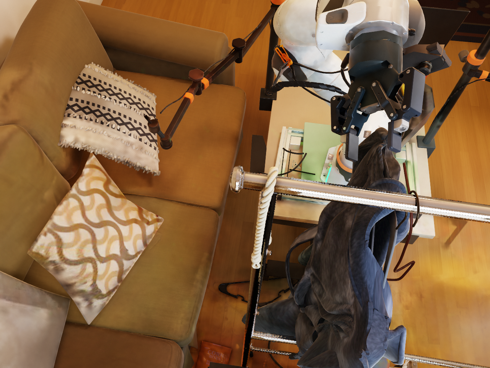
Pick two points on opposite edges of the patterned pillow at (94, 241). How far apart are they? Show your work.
Actual span ≈ 34.0 cm
Opposite edges: (53, 212), (131, 267)
Span in the image = √((131 − 53)² + (267 − 212)²) = 95 px
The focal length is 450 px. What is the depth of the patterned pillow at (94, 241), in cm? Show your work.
Distance from the camera = focal length × actual span / span in the image = 450 × 34.0 / 95 = 161.1 cm
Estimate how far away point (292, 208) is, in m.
1.60
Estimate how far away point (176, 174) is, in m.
1.98
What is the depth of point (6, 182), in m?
1.51
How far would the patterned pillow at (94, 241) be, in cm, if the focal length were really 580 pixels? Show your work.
Distance from the camera = focal length × actual span / span in the image = 580 × 34.0 / 95 = 207.6 cm
